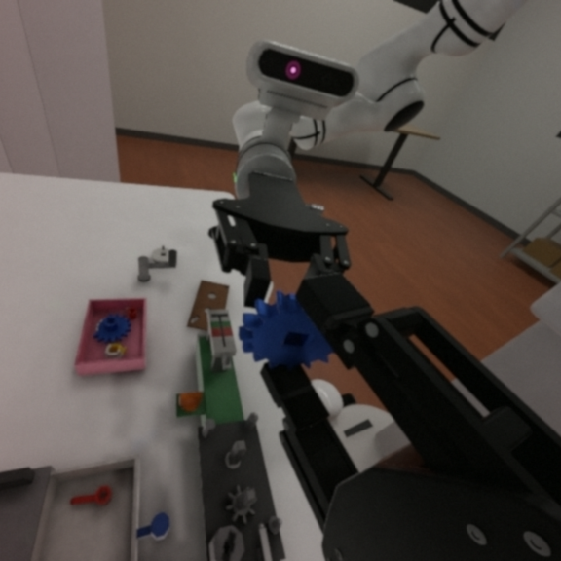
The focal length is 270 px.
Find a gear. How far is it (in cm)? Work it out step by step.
Location: (110, 324)
Edges: (98, 341), (125, 318)
Size in pixels = √((125 − 98)² + (341 − 318)²) = 35 px
Actual size ≈ 4.4 cm
Depth = focal length × actual size / size in pixels = 270 × 4.4 / 35 = 33.9 cm
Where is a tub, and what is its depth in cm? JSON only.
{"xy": [92, 355], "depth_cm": 33.6}
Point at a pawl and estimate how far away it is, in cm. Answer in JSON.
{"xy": [99, 494], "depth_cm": 23.2}
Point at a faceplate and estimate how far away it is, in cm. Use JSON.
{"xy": [217, 303], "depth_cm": 44.2}
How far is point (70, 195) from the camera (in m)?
0.591
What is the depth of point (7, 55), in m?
0.757
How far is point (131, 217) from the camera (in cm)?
57.8
